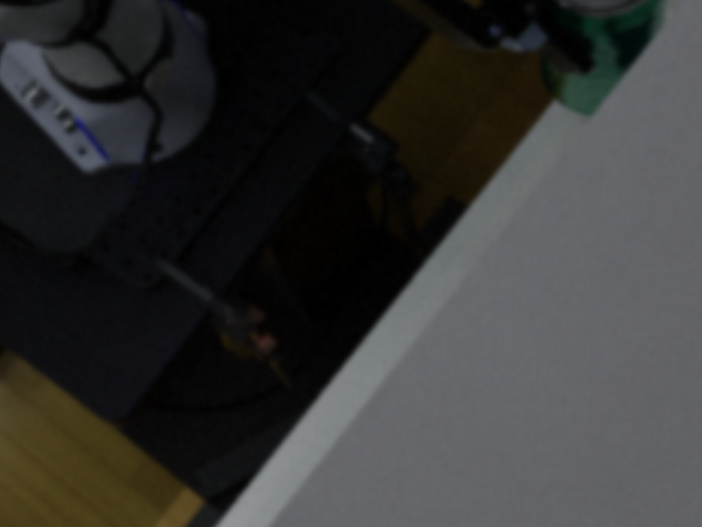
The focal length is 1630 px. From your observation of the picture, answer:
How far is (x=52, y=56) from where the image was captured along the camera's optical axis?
4.476ft

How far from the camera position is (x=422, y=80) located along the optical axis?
8.128ft

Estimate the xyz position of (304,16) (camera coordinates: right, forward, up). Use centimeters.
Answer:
(-4.6, 156.5, 23.6)

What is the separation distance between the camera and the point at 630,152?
0.448 meters

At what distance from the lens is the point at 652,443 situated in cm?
42.2

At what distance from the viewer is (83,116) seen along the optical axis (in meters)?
1.463

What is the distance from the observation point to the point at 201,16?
1.581 meters

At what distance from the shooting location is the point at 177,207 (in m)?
1.519

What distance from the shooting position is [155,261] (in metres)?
1.497

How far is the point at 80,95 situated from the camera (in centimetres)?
144.1
